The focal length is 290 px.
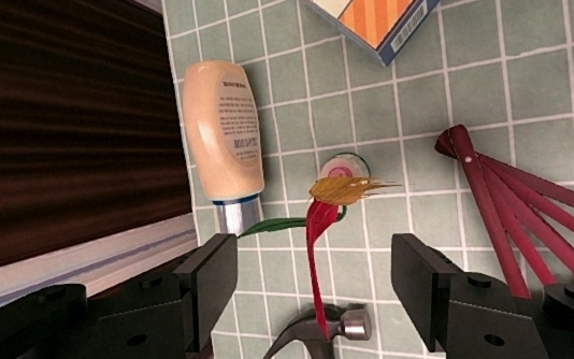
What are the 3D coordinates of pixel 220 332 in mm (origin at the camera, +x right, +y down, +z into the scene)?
(-70, 170, 341)

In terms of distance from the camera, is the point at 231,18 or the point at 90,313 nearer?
the point at 90,313

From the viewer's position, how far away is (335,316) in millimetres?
263

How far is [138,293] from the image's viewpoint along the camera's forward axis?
2.68 inches

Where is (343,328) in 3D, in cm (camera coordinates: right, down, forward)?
(5.1, 12.8, 25.2)

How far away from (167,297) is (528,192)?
235 mm

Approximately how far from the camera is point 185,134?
33.5 cm

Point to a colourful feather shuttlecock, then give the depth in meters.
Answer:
(348, 167), 0.240 meters

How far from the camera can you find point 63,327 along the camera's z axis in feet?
0.213

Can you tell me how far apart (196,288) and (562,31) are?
0.266 metres

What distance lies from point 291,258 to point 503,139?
0.687 feet

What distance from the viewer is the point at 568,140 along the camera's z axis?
184 millimetres

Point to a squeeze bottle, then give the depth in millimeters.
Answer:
(227, 92), 244 millimeters

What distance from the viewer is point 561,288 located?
0.061 metres

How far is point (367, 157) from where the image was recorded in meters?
0.247

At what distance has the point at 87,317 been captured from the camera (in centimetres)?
6.9

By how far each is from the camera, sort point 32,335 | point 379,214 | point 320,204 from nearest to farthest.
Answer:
point 32,335
point 320,204
point 379,214

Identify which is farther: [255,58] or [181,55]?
[181,55]

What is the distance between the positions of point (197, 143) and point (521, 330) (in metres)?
0.233
